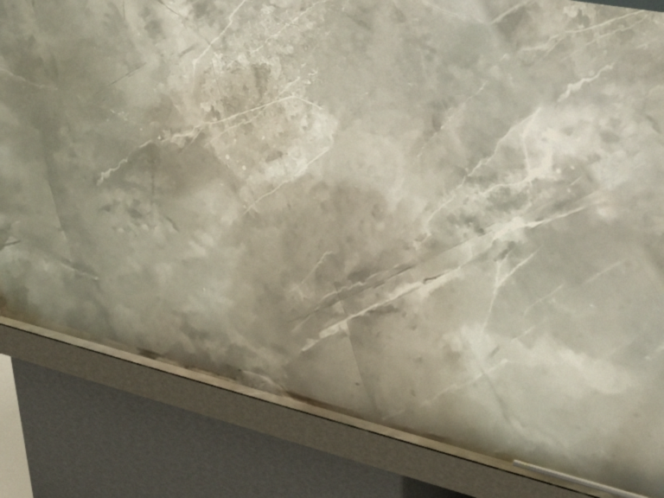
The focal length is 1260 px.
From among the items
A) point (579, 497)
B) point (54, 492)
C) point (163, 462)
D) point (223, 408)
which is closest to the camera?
point (579, 497)

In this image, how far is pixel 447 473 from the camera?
113.9 cm

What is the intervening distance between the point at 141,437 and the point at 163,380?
105mm

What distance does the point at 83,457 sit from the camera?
138.9cm

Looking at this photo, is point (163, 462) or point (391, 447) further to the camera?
point (163, 462)

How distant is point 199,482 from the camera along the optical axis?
1.319 metres

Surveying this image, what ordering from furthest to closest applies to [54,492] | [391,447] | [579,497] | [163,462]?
[54,492]
[163,462]
[391,447]
[579,497]

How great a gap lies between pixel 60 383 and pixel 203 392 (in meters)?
0.200

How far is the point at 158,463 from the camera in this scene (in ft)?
4.383

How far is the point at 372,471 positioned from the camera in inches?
47.20

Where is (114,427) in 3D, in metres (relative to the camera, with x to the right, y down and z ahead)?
(-0.232, 0.190, 1.343)

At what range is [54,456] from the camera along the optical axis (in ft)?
4.632

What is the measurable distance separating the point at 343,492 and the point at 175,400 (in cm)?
19.2

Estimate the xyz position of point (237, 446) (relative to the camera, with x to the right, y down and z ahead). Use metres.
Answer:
(-0.095, 0.199, 1.269)

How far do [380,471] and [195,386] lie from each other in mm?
201

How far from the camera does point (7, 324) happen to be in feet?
4.367

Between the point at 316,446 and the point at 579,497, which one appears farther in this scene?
the point at 316,446

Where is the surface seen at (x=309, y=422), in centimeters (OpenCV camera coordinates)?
(-2.1, 16.4, 119.0)

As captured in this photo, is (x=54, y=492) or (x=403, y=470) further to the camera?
(x=54, y=492)

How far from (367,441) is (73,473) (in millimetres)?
410

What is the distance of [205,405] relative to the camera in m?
1.245

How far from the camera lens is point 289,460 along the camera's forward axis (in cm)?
124.4

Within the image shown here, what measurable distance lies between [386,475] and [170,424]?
0.803 feet
